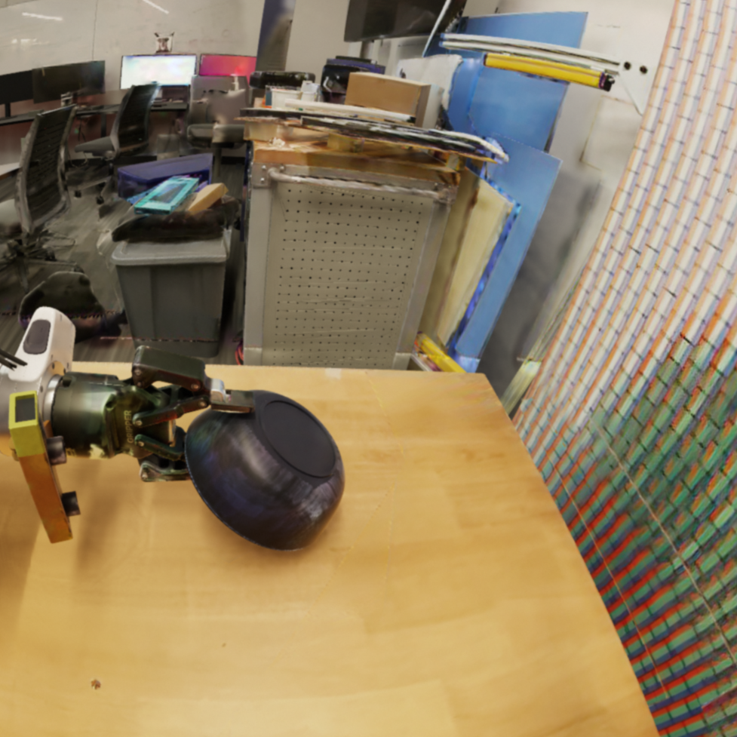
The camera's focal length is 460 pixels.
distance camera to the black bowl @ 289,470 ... 365 millimeters
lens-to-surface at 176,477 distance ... 391 millimeters
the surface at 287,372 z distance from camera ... 647 millimeters
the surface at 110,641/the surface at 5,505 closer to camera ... The surface at 110,641
